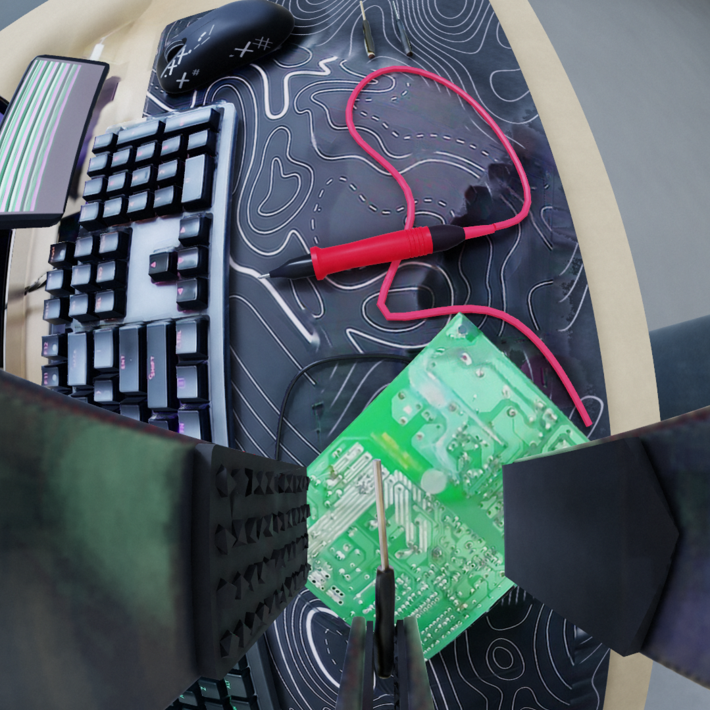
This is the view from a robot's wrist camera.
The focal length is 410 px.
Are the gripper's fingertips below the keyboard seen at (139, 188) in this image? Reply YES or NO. YES.
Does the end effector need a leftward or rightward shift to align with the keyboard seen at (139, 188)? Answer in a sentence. In the photo, the keyboard seen at (139, 188) is found to the left of the gripper.
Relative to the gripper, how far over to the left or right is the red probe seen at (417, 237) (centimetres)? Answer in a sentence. The left/right displacement of the red probe seen at (417, 237) relative to the tool tip is 1.8 cm right.
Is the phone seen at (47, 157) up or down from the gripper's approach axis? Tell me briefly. Move up.
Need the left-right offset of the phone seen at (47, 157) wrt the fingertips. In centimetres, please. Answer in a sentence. The side offset from the fingertips to the phone seen at (47, 157) works out to 23.0 cm left.
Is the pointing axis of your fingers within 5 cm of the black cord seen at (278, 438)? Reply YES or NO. NO
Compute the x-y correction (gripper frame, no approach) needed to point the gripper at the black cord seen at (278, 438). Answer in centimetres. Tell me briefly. Go 5.9 cm left and 3.7 cm up.
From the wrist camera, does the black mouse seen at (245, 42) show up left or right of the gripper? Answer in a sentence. In the photo, the black mouse seen at (245, 42) is found to the left of the gripper.
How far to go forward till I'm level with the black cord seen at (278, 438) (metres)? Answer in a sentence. The approach depth from the fingertips to the black cord seen at (278, 438) is about 0.114 m.
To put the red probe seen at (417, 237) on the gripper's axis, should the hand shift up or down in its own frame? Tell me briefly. Move the gripper up.
